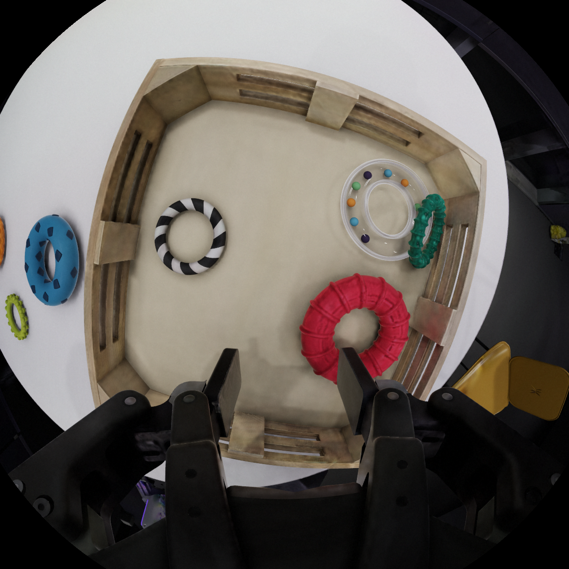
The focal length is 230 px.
Camera frame vertical offset sign from the gripper axis for point (30, 279):
up
in-plane offset from the tool axis to the dark green ring at (415, 250):
0.09 m to the right / 0.06 m up
required lateral move for the red ring at (318, 311):
right
the clear ring at (364, 185) z-depth:
0.15 m
Image-frame vertical shift to point the jaws at the blue ring at (38, 279):
up
gripper line to the clear ring at (364, 185), vertical (wrist cam):
0.11 m up
